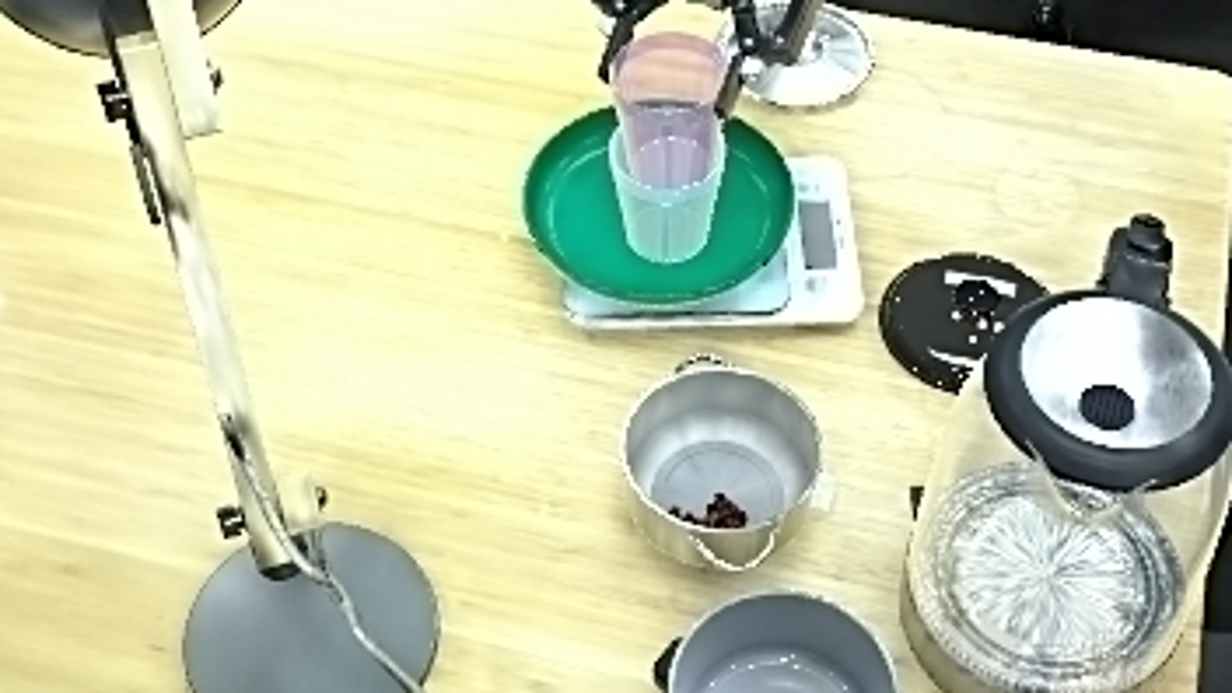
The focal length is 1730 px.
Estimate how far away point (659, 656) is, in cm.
100.5
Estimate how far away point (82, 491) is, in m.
1.089
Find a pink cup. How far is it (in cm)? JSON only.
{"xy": [645, 92], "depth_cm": 110.6}
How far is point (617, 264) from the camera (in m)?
1.160
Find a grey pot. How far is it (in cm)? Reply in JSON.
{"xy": [789, 659], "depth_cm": 99.7}
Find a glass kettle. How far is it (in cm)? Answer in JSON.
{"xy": [1090, 537], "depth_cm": 82.9}
